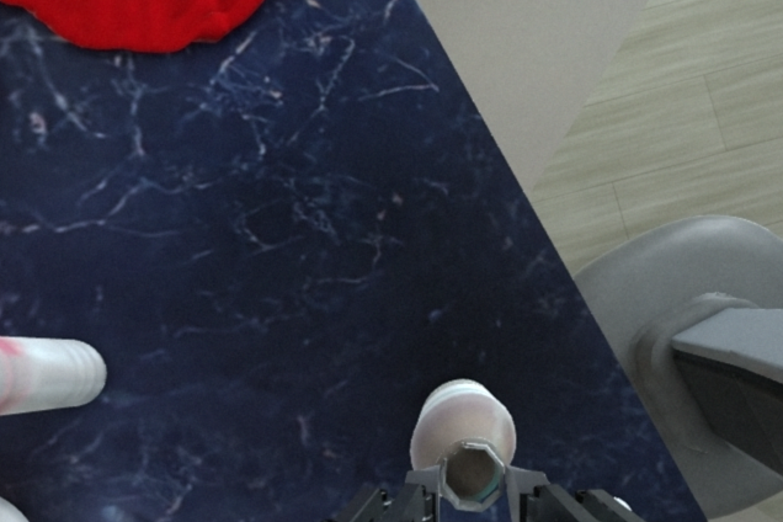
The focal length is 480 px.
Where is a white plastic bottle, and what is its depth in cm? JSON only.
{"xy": [32, 373], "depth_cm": 36.0}
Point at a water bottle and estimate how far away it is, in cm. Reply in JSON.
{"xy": [462, 421], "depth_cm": 25.2}
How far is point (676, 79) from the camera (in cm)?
118.2
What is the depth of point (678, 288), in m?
0.894
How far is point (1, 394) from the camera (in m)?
0.338
